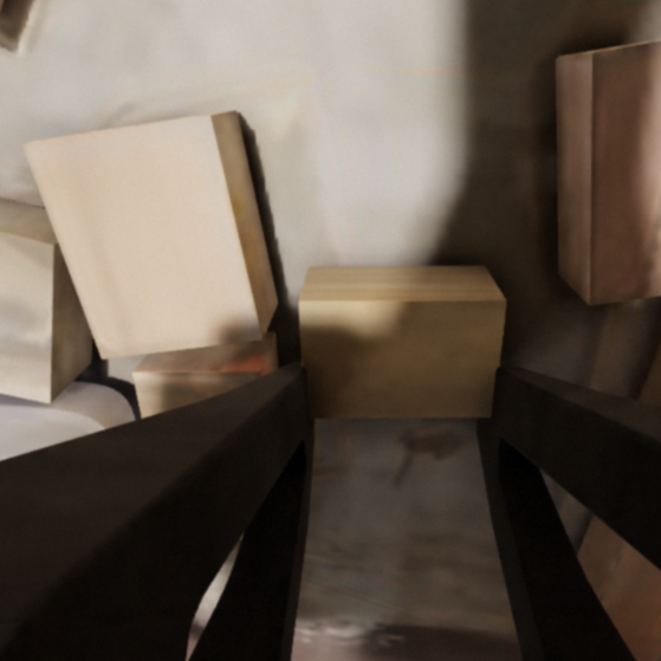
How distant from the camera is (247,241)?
0.265 feet

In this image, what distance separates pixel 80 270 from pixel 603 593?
10.4cm

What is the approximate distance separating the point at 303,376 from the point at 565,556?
0.043 m

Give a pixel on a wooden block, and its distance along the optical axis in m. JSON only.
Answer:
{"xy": [419, 337], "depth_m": 0.080}

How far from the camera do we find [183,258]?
0.257 feet

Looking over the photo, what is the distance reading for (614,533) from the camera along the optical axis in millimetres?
94

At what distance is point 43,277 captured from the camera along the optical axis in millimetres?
82

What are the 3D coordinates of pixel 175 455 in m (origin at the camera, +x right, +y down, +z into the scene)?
(-0.011, 0.009, 0.038)

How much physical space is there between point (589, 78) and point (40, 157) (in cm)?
7.1

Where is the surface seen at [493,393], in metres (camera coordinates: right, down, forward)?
(0.025, 0.010, 0.083)

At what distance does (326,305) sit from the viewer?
79 millimetres

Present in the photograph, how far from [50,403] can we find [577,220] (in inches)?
3.46

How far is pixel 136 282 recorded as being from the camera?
80mm

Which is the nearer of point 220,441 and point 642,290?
point 220,441

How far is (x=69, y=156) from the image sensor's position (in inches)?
2.90

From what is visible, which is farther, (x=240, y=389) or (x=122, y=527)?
(x=240, y=389)

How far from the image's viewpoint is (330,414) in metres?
0.087

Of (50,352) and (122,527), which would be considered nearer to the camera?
(122,527)
